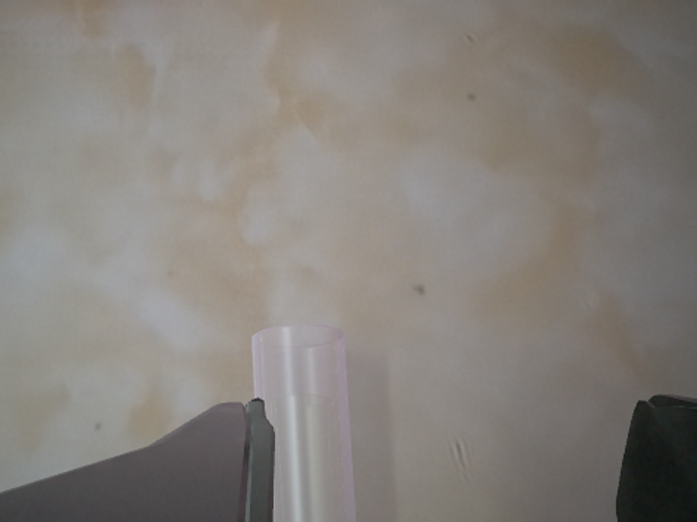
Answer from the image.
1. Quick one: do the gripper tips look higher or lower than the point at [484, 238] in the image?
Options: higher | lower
lower
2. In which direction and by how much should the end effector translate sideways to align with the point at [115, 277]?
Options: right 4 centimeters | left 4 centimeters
left 4 centimeters
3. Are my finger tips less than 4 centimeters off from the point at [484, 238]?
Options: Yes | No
No
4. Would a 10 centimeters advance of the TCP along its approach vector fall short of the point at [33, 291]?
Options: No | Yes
No
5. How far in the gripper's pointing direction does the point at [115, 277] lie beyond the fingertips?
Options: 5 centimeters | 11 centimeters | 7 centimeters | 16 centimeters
7 centimeters
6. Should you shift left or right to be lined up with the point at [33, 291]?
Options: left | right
left
